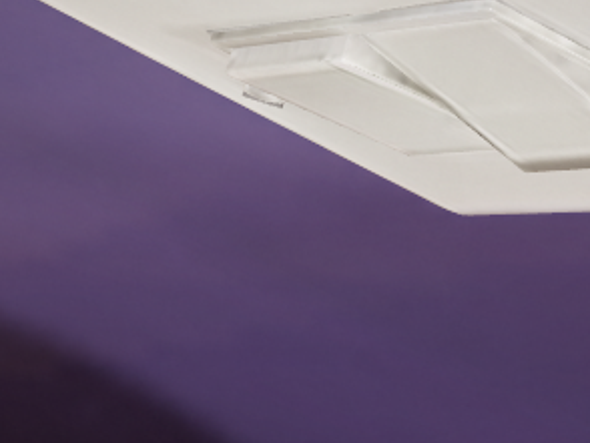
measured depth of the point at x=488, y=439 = 72 cm
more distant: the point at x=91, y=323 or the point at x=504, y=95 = the point at x=91, y=323
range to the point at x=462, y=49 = 47 cm
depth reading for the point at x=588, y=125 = 47 cm
